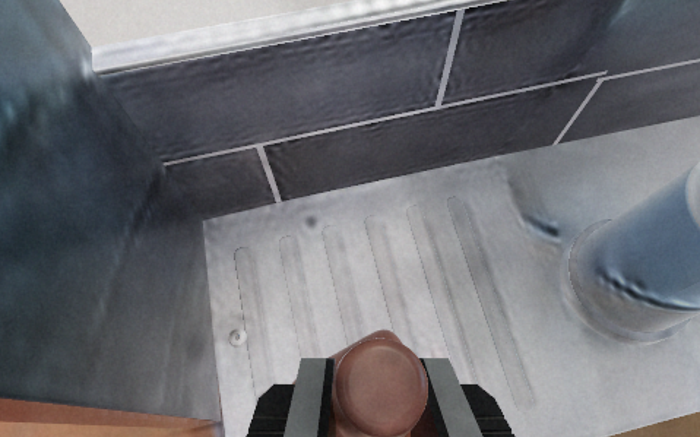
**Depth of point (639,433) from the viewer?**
Approximately 0.276 m

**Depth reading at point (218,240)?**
Approximately 0.211 m

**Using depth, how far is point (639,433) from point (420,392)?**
Approximately 0.260 m

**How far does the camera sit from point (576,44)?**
Approximately 0.163 m

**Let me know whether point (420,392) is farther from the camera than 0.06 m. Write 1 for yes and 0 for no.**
1

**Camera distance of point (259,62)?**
Approximately 0.137 m

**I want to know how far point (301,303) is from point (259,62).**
Approximately 0.100 m

